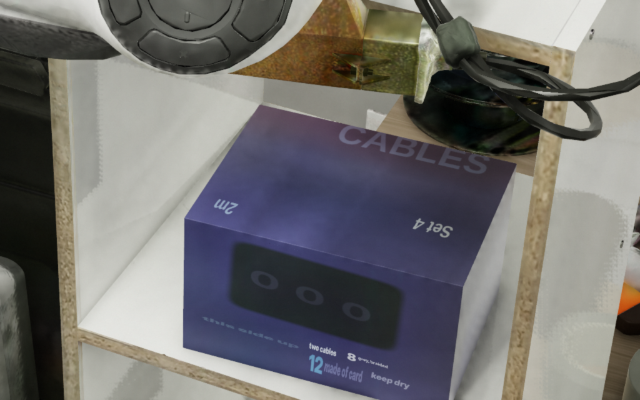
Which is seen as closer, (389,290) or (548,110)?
(548,110)

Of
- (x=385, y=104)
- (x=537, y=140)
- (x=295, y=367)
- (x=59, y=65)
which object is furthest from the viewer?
(x=385, y=104)

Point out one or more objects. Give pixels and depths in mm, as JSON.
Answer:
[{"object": "dark blue box", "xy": [285, 219], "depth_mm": 1149}]

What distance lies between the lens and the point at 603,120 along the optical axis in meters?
1.101

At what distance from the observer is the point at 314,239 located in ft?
3.723

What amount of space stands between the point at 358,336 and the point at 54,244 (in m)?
1.346

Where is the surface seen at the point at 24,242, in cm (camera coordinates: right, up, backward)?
(-39.0, -5.6, -246.5)

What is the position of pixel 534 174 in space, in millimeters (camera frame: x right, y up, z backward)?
(116, 14, -1008)

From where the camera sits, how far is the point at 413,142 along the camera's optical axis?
1.221m

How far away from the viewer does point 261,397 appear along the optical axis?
1188 millimetres

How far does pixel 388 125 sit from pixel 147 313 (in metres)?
0.891

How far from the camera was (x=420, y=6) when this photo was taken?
814 millimetres

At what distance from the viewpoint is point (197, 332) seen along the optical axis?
1.197 meters

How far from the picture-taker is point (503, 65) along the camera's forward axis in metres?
0.875

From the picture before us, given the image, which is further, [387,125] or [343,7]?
[387,125]

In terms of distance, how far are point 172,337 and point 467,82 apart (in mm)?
880

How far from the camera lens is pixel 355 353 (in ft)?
3.815

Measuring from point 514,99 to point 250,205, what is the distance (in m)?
0.384
